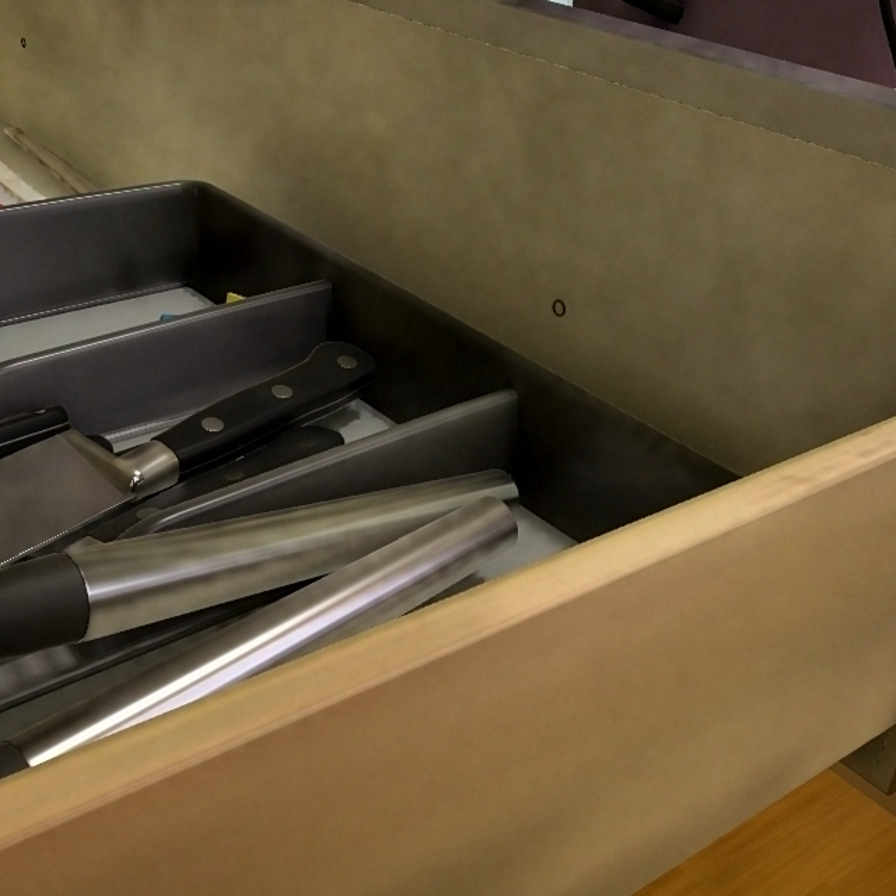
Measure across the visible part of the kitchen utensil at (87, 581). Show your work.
Actual size ≈ 2.1 cm
Opposite edges: (79, 549), (101, 636)
Apparent size = √((101 - 79)² + (636 - 549)²) = 90 px
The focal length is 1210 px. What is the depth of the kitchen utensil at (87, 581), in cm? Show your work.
Depth = focal length · actual size / apparent size = 1210 · 2.1 / 90 = 28.2 cm
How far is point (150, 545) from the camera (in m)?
0.30
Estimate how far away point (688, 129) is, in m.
0.35
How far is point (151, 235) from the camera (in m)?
0.54
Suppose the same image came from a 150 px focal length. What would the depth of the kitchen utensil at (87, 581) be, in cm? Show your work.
Depth = focal length · actual size / apparent size = 150 · 2.1 / 90 = 3.5 cm
